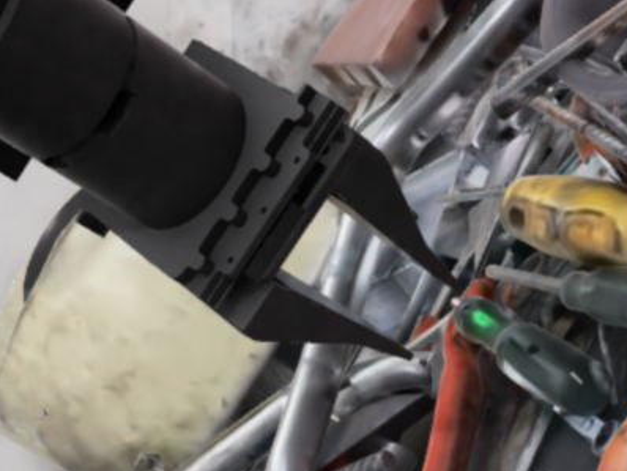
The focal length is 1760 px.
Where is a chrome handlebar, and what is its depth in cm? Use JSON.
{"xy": [306, 418], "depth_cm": 80.5}
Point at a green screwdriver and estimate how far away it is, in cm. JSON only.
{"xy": [577, 396], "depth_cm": 66.9}
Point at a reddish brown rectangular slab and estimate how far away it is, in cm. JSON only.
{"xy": [364, 55], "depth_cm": 99.8}
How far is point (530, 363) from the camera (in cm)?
69.1
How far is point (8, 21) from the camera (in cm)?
53.1
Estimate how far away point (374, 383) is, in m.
0.817
